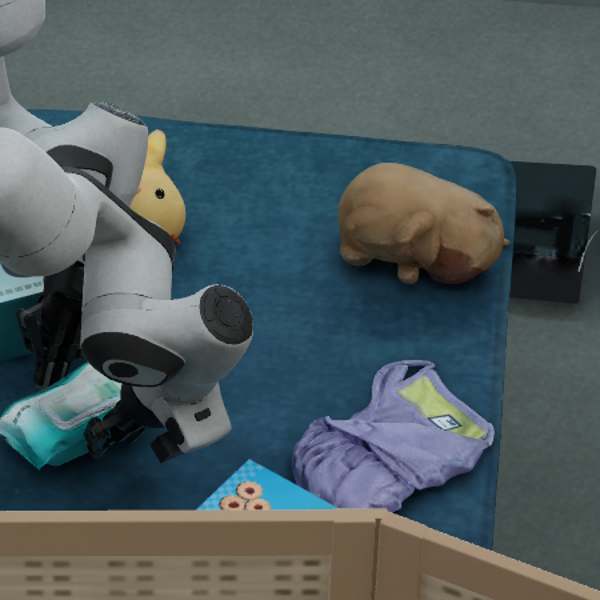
**Question:** how long is the brown plush capybara actually, not in the image
[meters] Format: JSON
**Answer:** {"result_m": 0.21}

**Question:** Measure the width of the brown plush capybara from the image. [meters] Format: JSON
**Answer:** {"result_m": 0.14}

**Question:** Please tell me the depth of the purple cloth garment as seen from the camera. [meters] Format: JSON
**Answer:** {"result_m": 3.34}

